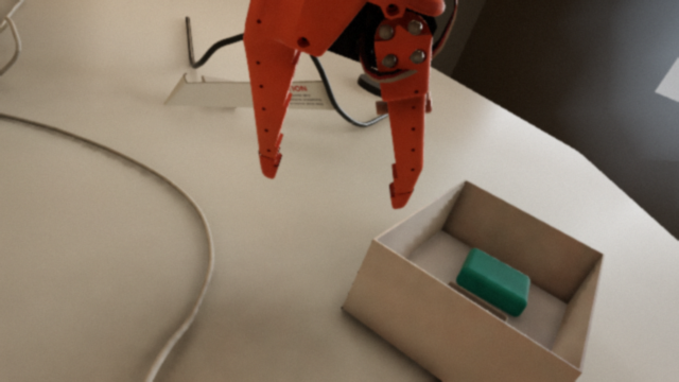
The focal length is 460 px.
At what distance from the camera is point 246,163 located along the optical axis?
37.7 cm

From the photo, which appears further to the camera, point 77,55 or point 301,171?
point 77,55

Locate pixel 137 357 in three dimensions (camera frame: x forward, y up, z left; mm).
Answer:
(193, -70, 85)

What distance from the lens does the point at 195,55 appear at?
581 mm

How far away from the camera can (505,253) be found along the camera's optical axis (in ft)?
1.202

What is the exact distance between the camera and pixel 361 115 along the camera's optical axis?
0.605 m

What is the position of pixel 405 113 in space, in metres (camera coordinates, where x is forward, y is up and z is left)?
(0.186, 0.032, -0.027)

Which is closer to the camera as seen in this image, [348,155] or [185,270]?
[185,270]

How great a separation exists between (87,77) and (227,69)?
192 millimetres

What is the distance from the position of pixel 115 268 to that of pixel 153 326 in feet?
0.138

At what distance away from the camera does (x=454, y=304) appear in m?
0.225

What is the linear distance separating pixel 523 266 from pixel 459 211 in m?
0.065

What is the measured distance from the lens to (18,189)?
0.257 meters

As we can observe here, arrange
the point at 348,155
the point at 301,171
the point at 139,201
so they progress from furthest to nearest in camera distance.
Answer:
the point at 348,155 → the point at 301,171 → the point at 139,201

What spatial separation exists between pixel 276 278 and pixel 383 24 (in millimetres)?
163

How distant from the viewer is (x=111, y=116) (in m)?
0.368

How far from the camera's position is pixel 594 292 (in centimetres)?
27.6
